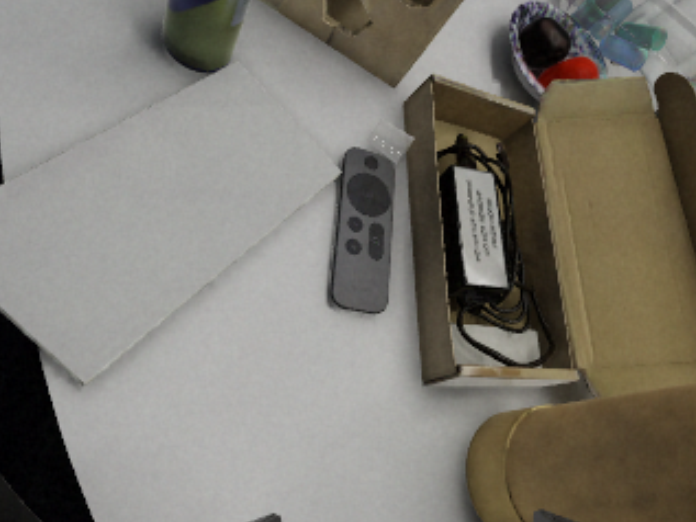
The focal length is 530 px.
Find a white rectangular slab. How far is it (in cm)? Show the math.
Pixel: (58, 244)
Edge pixels: (79, 143), (201, 291)
Size in the image = sqrt((201 - 79)**2 + (291 - 143)**2) = 192 px
True size ~ 11.8 cm
Depth = focal length * true size / size in the image = 530 * 11.8 / 192 = 32.6 cm
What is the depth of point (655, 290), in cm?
45.9
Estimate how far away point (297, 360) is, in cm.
36.0
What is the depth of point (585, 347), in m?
0.440
